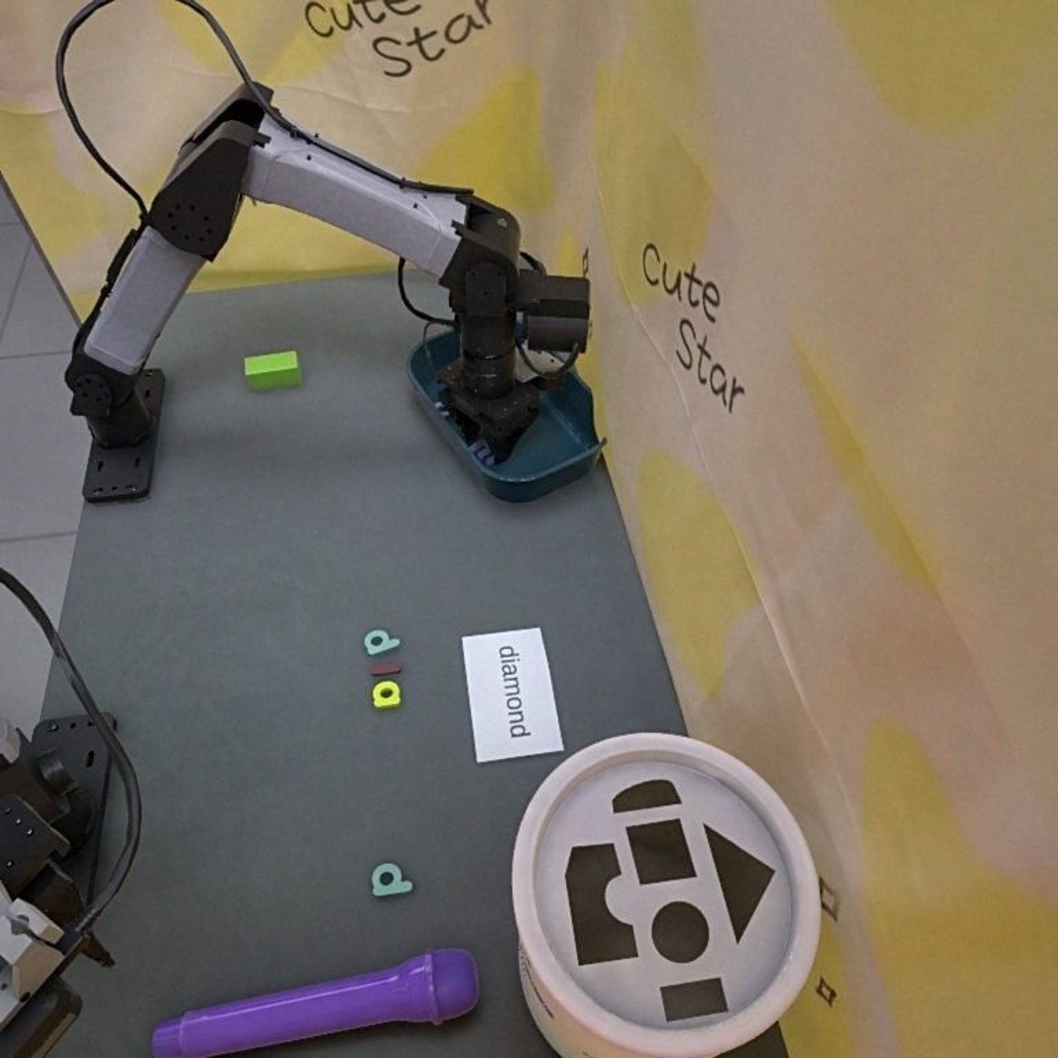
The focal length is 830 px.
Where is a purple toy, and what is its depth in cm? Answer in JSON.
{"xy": [418, 1000], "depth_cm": 61.2}
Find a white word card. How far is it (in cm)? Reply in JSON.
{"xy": [515, 689], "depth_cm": 80.4}
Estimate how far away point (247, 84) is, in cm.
65.8
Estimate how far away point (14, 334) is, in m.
2.187
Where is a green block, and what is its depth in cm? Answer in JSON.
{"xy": [267, 368], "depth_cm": 101.8}
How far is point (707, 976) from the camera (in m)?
0.474
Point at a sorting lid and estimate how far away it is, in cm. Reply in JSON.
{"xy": [772, 985], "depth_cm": 46.0}
